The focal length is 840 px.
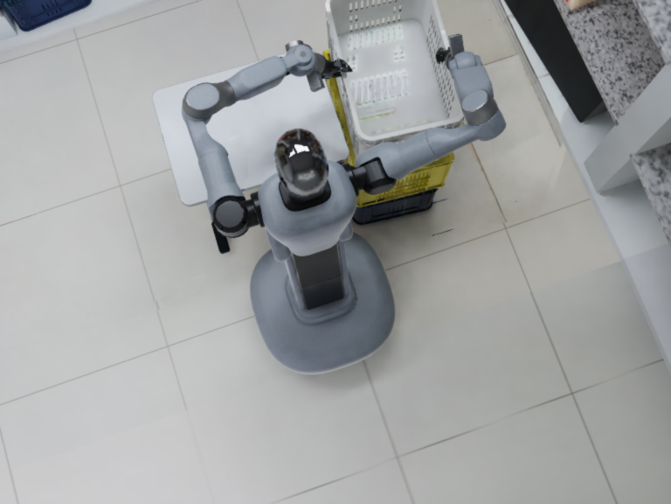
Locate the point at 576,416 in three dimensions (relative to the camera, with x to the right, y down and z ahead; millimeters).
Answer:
(1007, 686, 3525)

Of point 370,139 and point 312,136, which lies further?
point 370,139

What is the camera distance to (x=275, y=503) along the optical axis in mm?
3440

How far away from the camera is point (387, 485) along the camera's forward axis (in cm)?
345.8

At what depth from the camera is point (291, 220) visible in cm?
232.6

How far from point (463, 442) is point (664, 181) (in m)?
1.313

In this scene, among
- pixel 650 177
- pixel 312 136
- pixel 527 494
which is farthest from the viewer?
pixel 527 494

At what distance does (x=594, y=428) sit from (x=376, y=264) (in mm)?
1145

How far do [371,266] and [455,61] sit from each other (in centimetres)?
107.6

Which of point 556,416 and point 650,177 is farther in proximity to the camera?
point 556,416

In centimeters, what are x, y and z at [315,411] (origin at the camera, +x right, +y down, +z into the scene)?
(-8.2, 66.8, 352.9)

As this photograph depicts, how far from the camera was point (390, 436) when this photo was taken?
350.5cm

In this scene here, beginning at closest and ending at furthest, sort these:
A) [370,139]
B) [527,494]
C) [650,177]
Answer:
[370,139]
[650,177]
[527,494]

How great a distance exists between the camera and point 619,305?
11.935ft

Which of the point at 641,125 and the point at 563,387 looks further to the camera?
the point at 563,387

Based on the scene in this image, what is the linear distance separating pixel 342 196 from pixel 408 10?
1070mm

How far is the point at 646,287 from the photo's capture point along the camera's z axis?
361.2cm

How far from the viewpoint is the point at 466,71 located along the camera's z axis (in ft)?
8.177

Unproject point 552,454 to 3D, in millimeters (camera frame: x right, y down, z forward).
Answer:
(899, 837, 3488)

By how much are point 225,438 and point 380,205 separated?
3.822 ft

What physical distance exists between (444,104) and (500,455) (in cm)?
146.8

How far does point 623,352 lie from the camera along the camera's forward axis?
11.778ft

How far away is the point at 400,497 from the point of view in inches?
135.69
